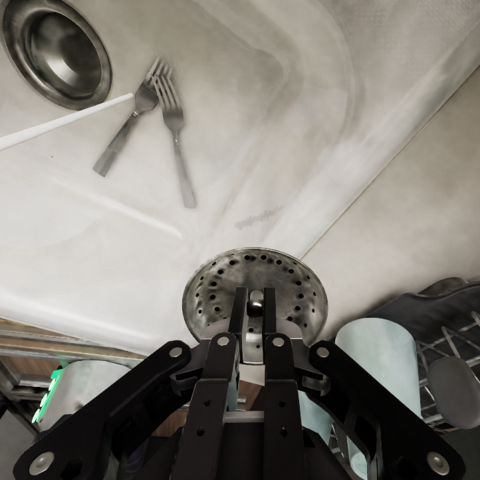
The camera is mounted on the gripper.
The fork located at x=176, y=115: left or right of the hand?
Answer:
left
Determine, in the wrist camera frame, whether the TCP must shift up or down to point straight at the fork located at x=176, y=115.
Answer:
up
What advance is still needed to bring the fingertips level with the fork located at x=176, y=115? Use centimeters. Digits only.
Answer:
27.3
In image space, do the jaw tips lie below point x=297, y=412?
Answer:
no
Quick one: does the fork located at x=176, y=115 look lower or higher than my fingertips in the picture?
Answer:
higher
